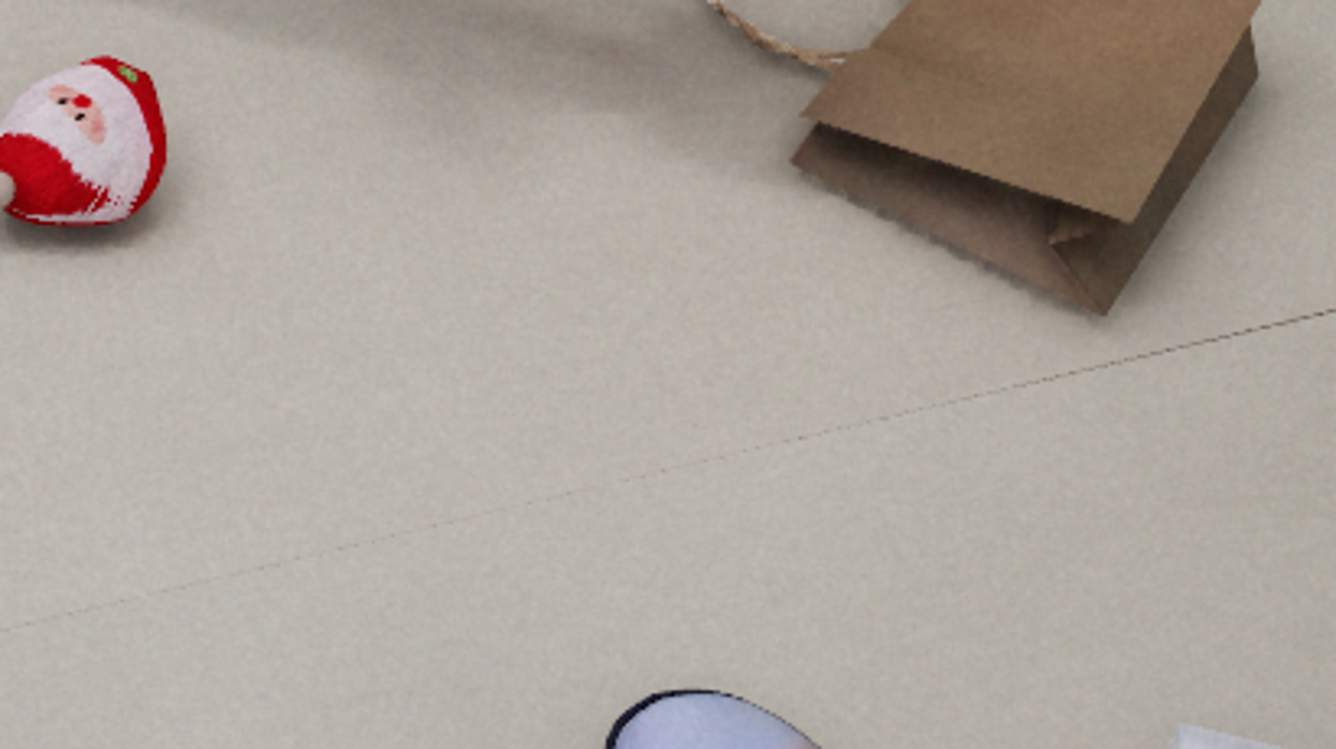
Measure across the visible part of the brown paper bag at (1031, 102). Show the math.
Actual span: about 21.2 cm
Edge pixels: (750, 42), (1218, 142)
Span in pixels = sqrt((1218 - 750)^2 + (142 - 42)^2) = 479 px
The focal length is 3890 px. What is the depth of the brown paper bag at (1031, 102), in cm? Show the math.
Distance from the camera = focal length * actual span / span in pixels = 3890 * 21.2 / 479 = 172.2 cm
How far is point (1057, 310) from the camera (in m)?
1.60
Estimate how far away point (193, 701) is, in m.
1.32
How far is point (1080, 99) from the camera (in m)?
1.64
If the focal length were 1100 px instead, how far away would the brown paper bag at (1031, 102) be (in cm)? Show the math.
Distance from the camera = focal length * actual span / span in pixels = 1100 * 21.2 / 479 = 48.7 cm
